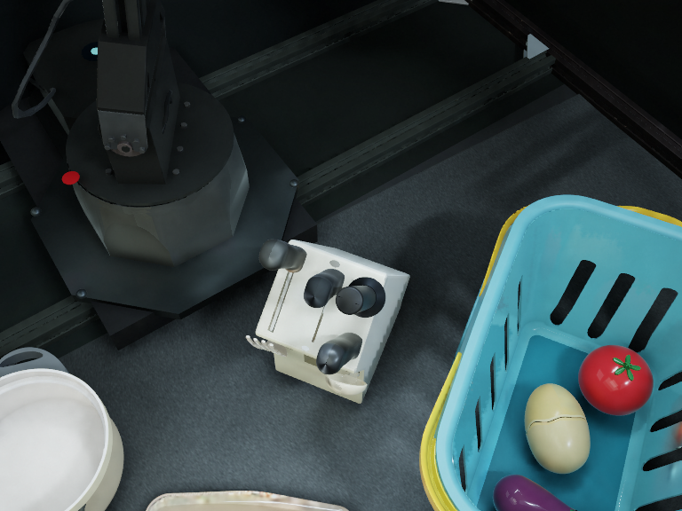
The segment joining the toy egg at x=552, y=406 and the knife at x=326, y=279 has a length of 20.6 cm.
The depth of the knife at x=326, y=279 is 39.1 cm.
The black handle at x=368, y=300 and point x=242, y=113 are 36.1 cm apart.
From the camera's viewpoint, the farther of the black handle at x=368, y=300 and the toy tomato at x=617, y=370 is the toy tomato.
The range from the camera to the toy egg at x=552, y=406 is 49.1 cm.
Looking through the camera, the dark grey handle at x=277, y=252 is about 39.1 cm away.
